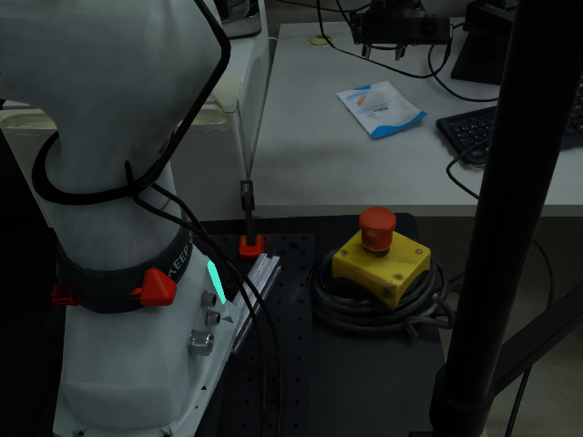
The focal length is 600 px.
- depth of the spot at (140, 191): 46.3 centimetres
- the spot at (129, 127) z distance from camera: 39.7 centimetres
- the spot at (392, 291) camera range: 62.9 centimetres
